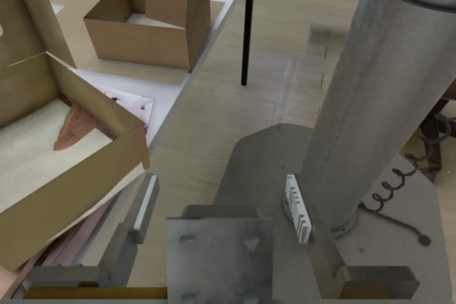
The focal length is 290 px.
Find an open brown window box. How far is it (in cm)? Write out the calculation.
Position in the image: (174, 51)
Endpoints: (86, 27), (208, 27)
Apparent size = 208 - 86 = 122 px
Physical size ~ 20.3 cm
Depth = focal length * physical size / apparent size = 290 * 20.3 / 122 = 48.3 cm
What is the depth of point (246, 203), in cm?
79.5
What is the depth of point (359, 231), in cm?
74.8
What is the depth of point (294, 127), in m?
0.96
